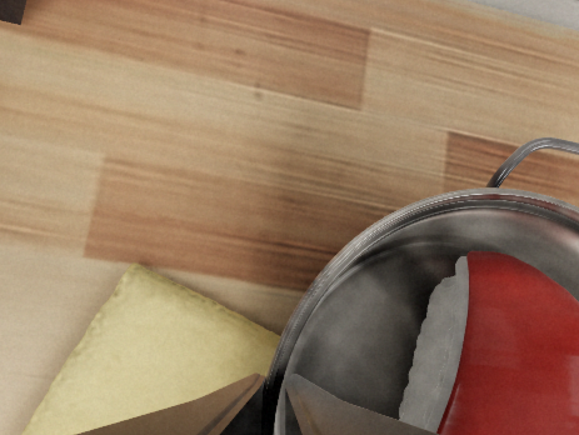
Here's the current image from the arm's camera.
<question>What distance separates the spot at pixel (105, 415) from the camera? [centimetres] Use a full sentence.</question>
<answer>The spot at pixel (105, 415) sits 12 centimetres from the camera.</answer>
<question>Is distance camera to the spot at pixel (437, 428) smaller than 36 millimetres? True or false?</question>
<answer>False.</answer>
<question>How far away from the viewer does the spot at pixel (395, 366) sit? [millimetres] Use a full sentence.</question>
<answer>The camera sees the spot at pixel (395, 366) at a depth of 113 millimetres.</answer>
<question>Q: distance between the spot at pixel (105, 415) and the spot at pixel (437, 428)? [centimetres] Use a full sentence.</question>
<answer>The direct distance between the spot at pixel (105, 415) and the spot at pixel (437, 428) works out to 8 centimetres.</answer>
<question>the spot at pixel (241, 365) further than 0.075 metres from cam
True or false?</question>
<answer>True.</answer>
